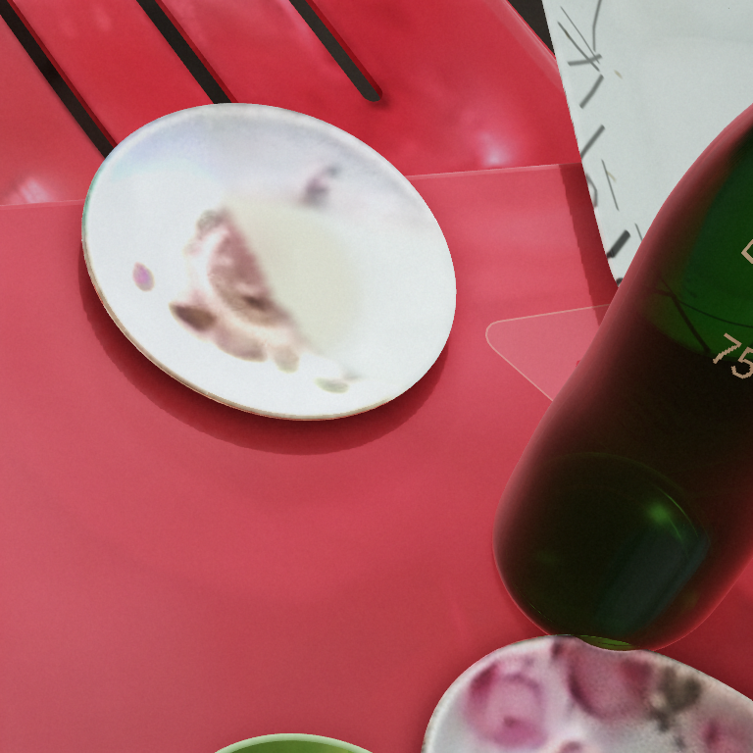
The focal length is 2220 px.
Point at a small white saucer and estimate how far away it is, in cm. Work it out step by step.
Pixel: (232, 304)
Opposite edges: (95, 173), (443, 347)
Size in pixels = √((443 - 95)² + (347 - 173)²) = 389 px
Real size ≈ 12.7 cm
Depth = focal length × real size / size in pixels = 2220 × 12.7 / 389 = 72.5 cm
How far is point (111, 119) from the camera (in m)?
1.18
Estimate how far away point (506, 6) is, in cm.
129.5
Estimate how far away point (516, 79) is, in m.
1.27
